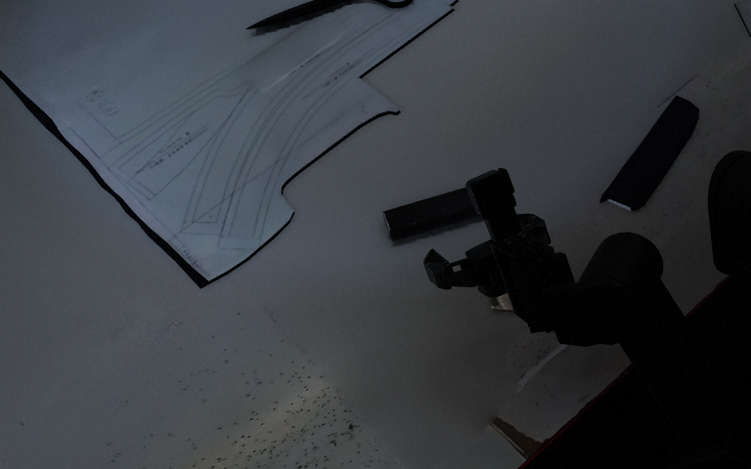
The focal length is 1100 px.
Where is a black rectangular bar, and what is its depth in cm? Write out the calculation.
Location: (418, 213)
Opposite edges: (426, 198), (435, 228)
Span in the image = sqrt((435 - 426)**2 + (228 - 198)**2) = 31 px
Real span ~ 4.6 cm
Distance = focal length * real span / span in the image = 1100 * 4.6 / 31 = 163.2 cm
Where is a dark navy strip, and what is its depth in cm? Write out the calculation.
Location: (679, 115)
Opposite edges: (637, 146), (669, 170)
Span in the image = sqrt((669 - 637)**2 + (170 - 146)**2) = 40 px
Real span ~ 6.0 cm
Distance = focal length * real span / span in the image = 1100 * 6.0 / 40 = 165.0 cm
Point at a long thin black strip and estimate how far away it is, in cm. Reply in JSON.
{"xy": [168, 250], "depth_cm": 159.9}
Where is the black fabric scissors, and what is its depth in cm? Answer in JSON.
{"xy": [295, 13], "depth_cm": 182.3}
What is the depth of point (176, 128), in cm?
173.0
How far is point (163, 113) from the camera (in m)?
1.75
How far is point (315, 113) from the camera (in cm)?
171.4
